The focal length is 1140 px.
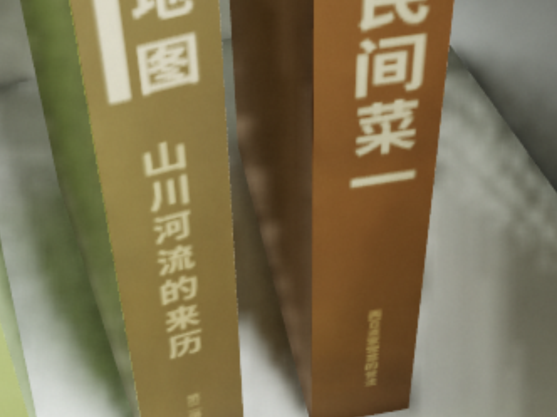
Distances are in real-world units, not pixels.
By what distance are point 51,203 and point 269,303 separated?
123 mm

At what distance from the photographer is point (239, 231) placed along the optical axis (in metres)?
0.532

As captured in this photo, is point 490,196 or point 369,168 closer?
point 369,168

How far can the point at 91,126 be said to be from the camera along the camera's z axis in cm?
31.8

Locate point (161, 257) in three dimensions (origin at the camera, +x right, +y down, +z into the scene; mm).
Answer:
(-37, 16, 364)

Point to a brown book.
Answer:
(99, 2)

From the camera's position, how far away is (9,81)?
2.000ft

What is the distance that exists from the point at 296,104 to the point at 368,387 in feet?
0.433

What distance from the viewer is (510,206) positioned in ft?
1.774

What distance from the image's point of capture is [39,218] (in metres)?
0.540

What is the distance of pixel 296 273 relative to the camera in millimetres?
430

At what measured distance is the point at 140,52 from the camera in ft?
1.006

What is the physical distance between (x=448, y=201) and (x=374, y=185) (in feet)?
0.610

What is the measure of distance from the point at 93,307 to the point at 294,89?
0.589ft

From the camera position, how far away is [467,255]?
51.9 cm

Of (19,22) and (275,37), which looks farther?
(19,22)

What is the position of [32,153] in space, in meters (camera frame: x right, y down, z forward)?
(-0.123, -0.028, 0.572)

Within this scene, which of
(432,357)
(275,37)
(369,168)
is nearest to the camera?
(369,168)
